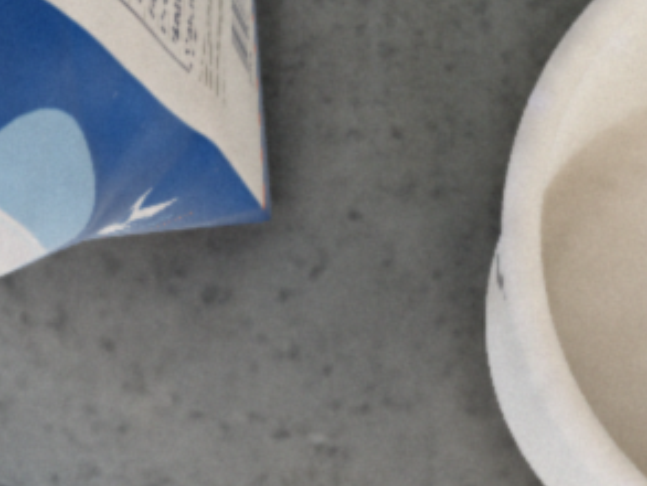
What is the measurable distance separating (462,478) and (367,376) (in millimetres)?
25

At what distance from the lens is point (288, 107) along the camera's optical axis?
0.313 metres

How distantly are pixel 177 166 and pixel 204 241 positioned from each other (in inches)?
2.00

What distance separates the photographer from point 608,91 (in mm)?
265

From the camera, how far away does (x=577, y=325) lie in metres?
0.299

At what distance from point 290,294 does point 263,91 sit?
0.039m

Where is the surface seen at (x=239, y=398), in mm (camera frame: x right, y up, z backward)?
(-15, -28, -303)

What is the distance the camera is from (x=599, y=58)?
0.231 m

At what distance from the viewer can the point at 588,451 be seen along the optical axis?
0.212 metres

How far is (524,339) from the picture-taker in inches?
8.48

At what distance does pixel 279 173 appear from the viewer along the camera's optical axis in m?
0.311

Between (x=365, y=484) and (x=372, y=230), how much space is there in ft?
0.152

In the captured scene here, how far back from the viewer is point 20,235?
213 millimetres

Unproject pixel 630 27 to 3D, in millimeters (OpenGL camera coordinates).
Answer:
(42, 30, -233)

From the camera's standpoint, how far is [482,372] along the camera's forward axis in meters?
0.303

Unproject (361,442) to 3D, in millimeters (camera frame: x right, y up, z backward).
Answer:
(7, -36, -301)
